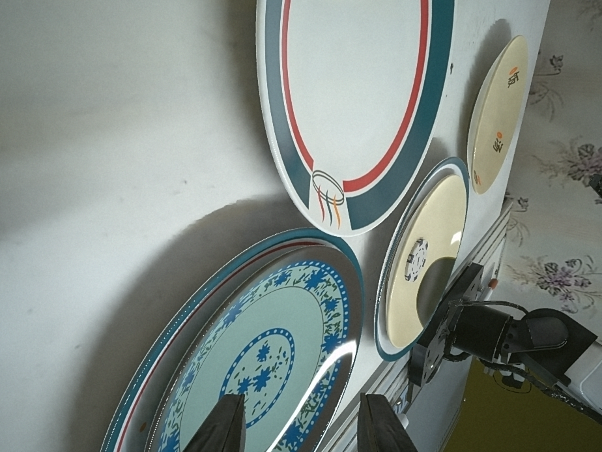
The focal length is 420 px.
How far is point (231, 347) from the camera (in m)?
0.187
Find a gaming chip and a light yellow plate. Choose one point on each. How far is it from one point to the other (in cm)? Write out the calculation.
Gaming chip: pixel (416, 261), depth ≈ 35.5 cm
Light yellow plate: pixel (401, 314), depth ≈ 36.7 cm
Gap across the image ≈ 4.8 cm
Depth gap = 36.7 − 35.5 = 1.2 cm
Distance = √(gap across the image² + depth gap²) = √(4.8² + 1.2²) = 4.9 cm
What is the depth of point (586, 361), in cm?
44.7
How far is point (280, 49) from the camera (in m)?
0.153
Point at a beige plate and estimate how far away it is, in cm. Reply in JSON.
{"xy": [510, 66], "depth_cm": 42.5}
